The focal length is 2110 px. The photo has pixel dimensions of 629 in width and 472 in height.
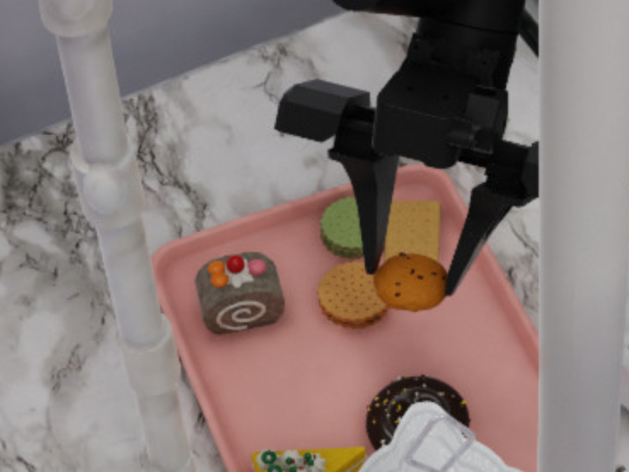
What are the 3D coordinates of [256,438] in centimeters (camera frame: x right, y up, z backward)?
(-3.8, -13.2, -136.7)

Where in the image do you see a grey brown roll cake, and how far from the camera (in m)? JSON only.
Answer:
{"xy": [220, 297], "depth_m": 1.394}

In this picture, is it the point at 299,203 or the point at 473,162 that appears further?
the point at 299,203

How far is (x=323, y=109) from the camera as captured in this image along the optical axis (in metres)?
1.199

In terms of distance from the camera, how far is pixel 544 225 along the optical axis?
0.584 m

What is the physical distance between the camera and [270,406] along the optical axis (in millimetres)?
1383

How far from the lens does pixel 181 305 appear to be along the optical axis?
1.439m

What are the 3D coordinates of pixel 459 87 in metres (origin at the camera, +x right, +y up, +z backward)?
(0.079, 0.081, -1.154)

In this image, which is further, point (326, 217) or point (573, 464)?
point (326, 217)

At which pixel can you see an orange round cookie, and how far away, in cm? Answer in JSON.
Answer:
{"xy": [406, 271], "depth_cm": 122.9}

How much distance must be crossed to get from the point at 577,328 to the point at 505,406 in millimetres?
770

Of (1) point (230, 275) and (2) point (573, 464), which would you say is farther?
(1) point (230, 275)

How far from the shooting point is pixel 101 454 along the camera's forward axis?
4.494 feet

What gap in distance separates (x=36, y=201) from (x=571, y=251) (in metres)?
0.967

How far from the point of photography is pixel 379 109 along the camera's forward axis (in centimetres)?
113.6

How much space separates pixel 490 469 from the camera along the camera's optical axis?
103.3cm

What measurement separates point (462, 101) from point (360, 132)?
84 millimetres

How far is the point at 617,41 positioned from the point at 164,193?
3.298 feet

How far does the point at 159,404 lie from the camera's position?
1.244 metres
